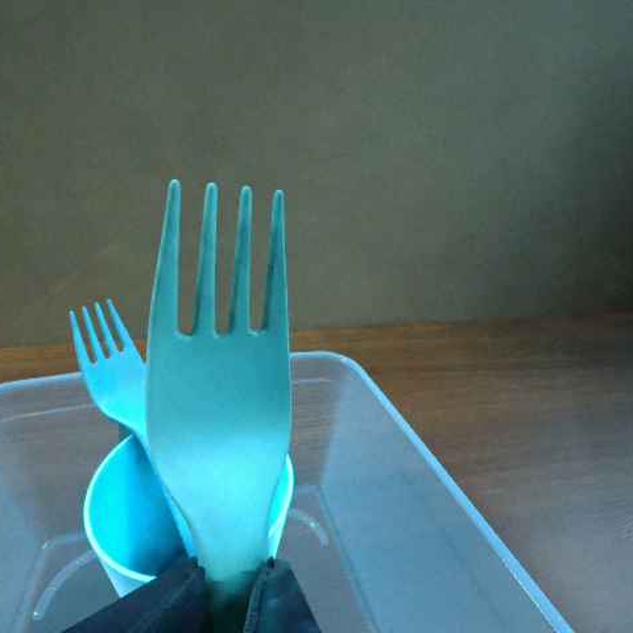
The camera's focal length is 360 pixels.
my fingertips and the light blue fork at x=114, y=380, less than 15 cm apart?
yes
